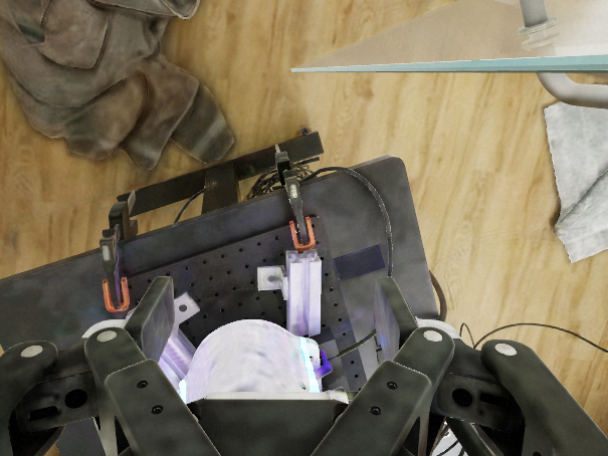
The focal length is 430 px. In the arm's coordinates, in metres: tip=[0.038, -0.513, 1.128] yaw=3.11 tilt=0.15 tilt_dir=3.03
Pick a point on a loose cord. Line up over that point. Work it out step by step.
Loose cord: at (388, 226)
Where the gripper would land: (226, 98)
Error right in the picture ≈ 0.198 m
Error up in the picture ≈ -0.118 m
Picture right, in the arm's axes = (cos(yaw), sin(yaw)) = (cos(3.11), sin(3.11)) = (-1.000, 0.032)
Picture up, in the arm's axes = (-sin(yaw), cos(yaw)) = (-0.032, -1.000)
Move = error right × picture right + error up × picture up = 0.198 × (-1.000, 0.032) + (-0.118) × (-0.032, -1.000) = (-0.194, 0.124) m
New position = tip + move = (0.038, -0.513) + (-0.194, 0.124) = (-0.156, -0.389) m
Length of the move = √((-0.194)² + 0.124²) = 0.230 m
Already lined up (within 0.02 m)? 0.230 ≥ 0.02, so no
